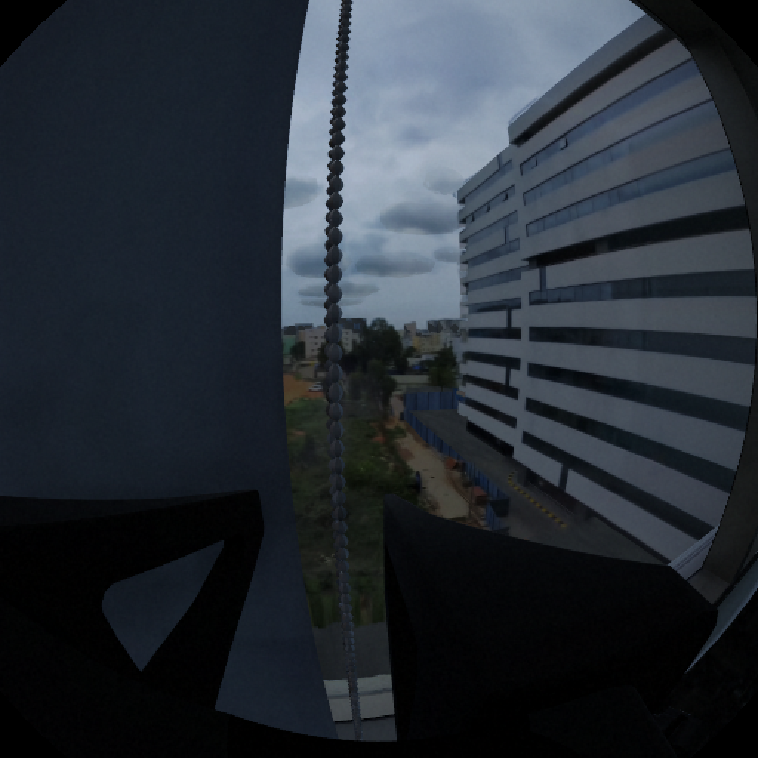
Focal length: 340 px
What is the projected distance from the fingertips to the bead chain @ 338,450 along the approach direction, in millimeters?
18 millimeters.
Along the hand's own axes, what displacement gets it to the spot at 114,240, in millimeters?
Left 90 millimeters, then up 90 millimeters, then forward 25 millimeters.
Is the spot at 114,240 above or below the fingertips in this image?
Above.
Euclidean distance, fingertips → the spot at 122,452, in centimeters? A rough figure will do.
9 centimeters.
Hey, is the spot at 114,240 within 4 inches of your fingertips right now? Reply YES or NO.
NO.
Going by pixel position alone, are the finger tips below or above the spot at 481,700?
Above.
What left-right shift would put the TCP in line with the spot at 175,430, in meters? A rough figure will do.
Left 0.06 meters.
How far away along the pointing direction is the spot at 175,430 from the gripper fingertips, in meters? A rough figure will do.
0.03 meters.
